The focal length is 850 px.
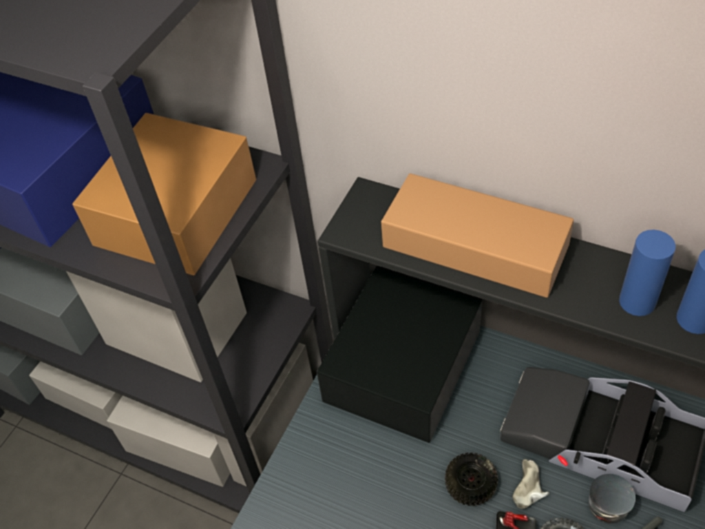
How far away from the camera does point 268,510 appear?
5.300 feet

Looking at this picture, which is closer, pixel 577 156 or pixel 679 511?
pixel 577 156

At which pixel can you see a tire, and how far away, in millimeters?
(482,467), 1602 millimeters

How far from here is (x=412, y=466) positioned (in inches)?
64.95

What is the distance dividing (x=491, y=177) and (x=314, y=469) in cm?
66.2

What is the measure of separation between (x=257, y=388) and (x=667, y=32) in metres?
1.182

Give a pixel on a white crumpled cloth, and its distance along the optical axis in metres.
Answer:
(526, 488), 1.585 metres

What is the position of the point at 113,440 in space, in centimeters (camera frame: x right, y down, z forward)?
(-68.9, 50.8, 244.5)

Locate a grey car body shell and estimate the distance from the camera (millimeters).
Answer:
[585, 411], 1666 millimeters

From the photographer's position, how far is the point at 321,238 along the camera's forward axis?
157.3 centimetres

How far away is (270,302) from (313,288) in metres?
0.144

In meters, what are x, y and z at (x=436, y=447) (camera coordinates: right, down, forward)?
(0.165, 0.361, 1.671)

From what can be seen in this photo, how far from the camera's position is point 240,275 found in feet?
7.195

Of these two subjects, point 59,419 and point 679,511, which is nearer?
point 679,511

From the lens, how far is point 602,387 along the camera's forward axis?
1.668 metres

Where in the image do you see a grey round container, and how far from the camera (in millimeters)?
(613,495), 1531 millimeters

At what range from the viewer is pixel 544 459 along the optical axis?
1.639 meters

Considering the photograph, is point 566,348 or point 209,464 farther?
point 209,464

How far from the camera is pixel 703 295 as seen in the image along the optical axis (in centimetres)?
131.0

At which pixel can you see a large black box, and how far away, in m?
(415, 362), 1.656 m

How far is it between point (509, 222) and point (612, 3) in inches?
16.75

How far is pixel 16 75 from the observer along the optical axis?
1.165m
